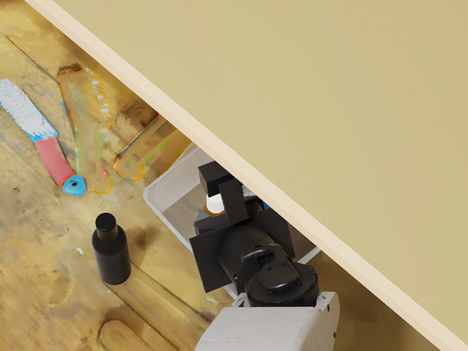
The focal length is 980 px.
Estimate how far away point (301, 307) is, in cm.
83.9
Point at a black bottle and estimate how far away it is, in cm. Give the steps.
Location: (115, 253)
Edge pixels: (95, 259), (128, 252)
Size in pixels = sqrt((128 - 95)^2 + (259 - 252)^2) = 34 px
Real size ≈ 3.5 cm
Distance from the camera = focal length * real size / size in pixels = 980 * 3.5 / 34 = 100.9 cm
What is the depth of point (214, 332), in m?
0.822
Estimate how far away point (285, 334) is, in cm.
79.7
